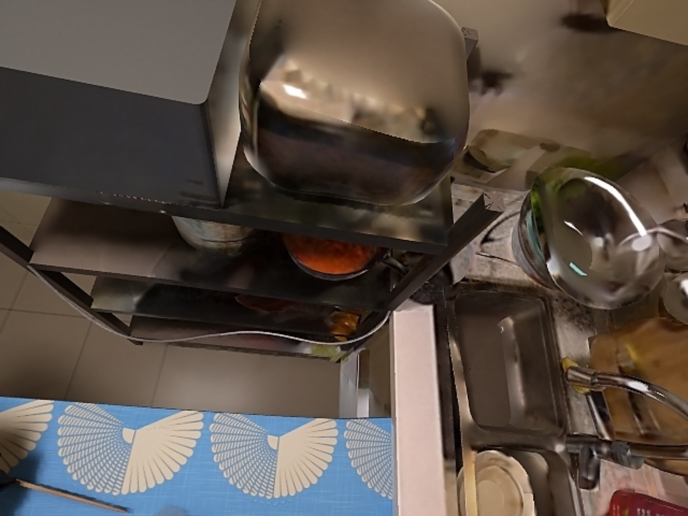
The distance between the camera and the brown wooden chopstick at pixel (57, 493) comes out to 25.9 in.
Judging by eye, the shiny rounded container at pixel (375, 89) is 15.8 in from the camera.
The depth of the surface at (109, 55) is 14.2 in.
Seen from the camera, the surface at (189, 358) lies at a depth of 60.0 in.
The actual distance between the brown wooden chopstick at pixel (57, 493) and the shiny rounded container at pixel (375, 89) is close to 33.0 in.
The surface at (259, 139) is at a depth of 17.5 in.
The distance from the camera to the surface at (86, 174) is 18.5 in.
